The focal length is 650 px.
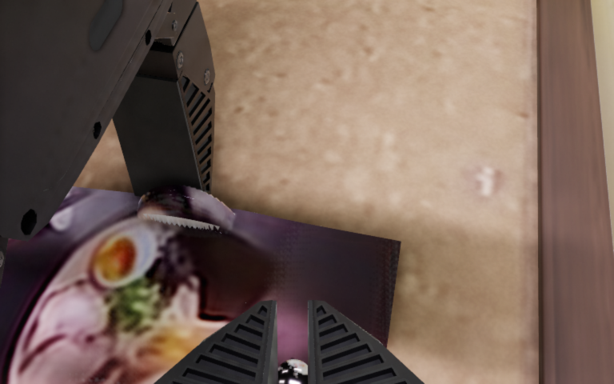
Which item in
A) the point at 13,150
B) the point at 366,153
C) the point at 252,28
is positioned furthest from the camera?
the point at 252,28

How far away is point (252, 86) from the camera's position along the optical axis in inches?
11.05

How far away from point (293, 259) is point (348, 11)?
145 millimetres

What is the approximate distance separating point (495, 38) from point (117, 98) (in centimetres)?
22.9

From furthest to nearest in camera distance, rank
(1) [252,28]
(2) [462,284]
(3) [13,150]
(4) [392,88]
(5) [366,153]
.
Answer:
(1) [252,28], (4) [392,88], (5) [366,153], (2) [462,284], (3) [13,150]

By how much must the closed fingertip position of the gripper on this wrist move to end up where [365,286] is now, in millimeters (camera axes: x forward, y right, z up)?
(48, 23, 9)

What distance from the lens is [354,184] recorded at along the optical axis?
0.248 meters

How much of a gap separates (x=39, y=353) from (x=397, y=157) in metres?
0.146

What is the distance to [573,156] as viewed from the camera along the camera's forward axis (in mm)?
251

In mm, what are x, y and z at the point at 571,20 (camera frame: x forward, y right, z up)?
(303, 123, 80)

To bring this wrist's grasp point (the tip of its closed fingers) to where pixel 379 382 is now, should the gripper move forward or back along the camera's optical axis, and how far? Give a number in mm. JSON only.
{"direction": "back", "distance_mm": 33}

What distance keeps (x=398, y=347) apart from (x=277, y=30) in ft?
0.540

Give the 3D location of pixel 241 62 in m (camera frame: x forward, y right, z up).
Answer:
(0.291, -0.030, 0.058)

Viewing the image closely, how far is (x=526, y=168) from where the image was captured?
253 millimetres

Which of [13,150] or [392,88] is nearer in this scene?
[13,150]

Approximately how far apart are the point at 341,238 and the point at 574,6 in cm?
17.7

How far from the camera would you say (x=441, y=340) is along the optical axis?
0.209 meters

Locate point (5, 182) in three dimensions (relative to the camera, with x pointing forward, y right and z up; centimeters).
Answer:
(8.5, -4.0, 0.1)

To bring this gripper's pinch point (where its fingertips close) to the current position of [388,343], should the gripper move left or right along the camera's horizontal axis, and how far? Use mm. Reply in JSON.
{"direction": "right", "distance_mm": 30}

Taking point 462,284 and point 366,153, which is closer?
point 462,284

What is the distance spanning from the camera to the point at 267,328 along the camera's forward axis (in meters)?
0.154

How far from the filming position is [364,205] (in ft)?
0.794

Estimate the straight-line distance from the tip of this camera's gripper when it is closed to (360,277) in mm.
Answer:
56

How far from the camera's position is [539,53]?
0.290 metres

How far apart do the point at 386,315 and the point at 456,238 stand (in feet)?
0.139

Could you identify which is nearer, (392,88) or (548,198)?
(548,198)

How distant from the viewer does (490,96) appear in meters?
0.278
